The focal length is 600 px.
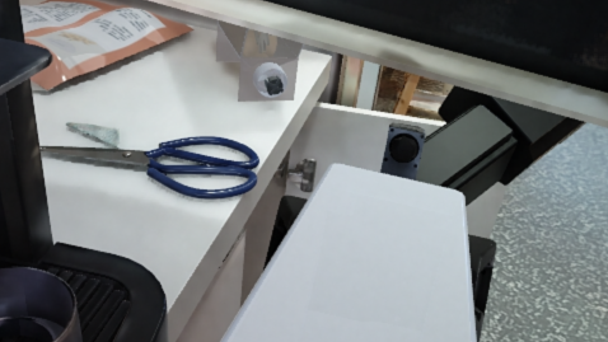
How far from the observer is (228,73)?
80.6 cm

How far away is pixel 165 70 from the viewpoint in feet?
2.586

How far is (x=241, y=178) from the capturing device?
59.0cm

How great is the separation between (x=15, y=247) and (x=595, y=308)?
1.922 m

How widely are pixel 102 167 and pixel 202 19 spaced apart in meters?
0.429

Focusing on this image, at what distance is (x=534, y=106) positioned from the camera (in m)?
0.238

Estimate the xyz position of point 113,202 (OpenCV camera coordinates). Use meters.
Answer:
(-0.161, 0.028, 0.535)

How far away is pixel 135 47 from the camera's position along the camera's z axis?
2.628 ft

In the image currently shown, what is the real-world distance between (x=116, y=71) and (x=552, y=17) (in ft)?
2.017

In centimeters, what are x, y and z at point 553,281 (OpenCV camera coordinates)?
(85.3, 37.8, 197.7)

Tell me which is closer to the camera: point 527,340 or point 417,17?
point 417,17

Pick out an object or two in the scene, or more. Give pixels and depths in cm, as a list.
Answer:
- blue handled scissors (122,157): 58.7 cm

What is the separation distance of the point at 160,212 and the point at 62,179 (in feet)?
0.320

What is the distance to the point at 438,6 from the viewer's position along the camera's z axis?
270 mm

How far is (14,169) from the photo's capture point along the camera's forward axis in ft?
1.123

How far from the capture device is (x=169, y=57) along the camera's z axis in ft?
2.708

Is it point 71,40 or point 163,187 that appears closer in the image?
point 163,187

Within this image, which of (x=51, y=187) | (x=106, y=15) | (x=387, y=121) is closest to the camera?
(x=51, y=187)
